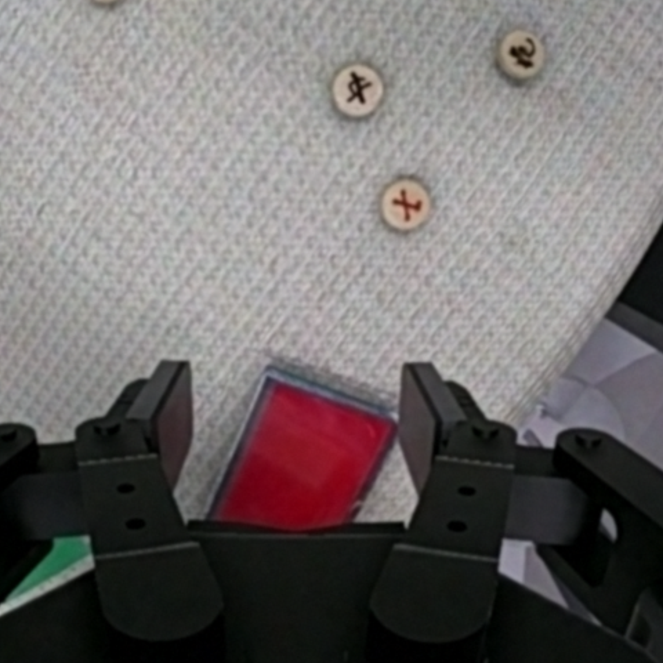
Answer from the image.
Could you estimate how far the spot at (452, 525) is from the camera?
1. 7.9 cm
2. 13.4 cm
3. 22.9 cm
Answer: 1
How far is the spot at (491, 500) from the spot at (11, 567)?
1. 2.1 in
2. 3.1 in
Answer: 2
